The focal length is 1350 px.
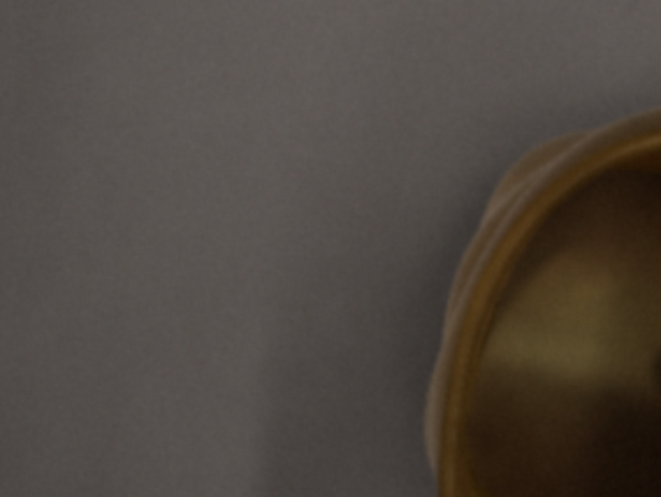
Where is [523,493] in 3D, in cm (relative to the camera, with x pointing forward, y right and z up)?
(21.0, 3.0, -3.8)

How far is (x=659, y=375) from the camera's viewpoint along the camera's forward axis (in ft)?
0.68

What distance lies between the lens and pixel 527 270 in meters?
0.21

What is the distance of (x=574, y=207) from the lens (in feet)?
0.68

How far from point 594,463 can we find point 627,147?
0.09 meters

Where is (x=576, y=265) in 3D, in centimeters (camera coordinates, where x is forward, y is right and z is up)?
(20.8, 3.8, -0.3)

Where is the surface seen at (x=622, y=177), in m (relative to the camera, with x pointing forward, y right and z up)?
(0.207, 0.046, 0.011)

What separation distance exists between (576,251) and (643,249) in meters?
0.01

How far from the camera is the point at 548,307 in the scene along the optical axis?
0.685 feet

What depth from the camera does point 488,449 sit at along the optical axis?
0.691ft

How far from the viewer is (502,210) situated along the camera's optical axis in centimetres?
16.7

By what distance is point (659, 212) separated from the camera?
0.21 meters

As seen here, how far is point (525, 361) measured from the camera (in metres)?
0.21

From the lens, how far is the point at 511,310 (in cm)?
20.9
